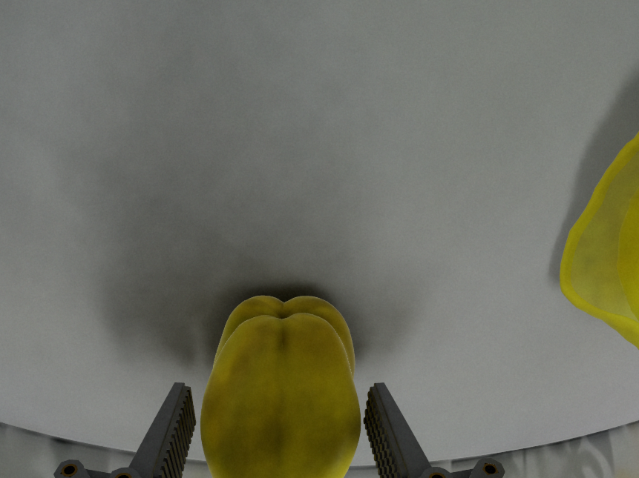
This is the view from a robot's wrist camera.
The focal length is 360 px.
Lining up with pixel (74, 290) — what's the left/right and up/down move for the gripper?
3.9 inches to the left, 2.0 inches up

Calculate the gripper-frame translation, excluding approach, that aligns the gripper with pixel (110, 288).
3.1 inches to the left, 2.0 inches up

Is the fingertip distance to pixel (554, 256) shorter than 8 inches?
yes

the depth at pixel (110, 288)?
around 6.2 inches

Need depth of pixel (74, 290) from the camera.
around 6.2 inches

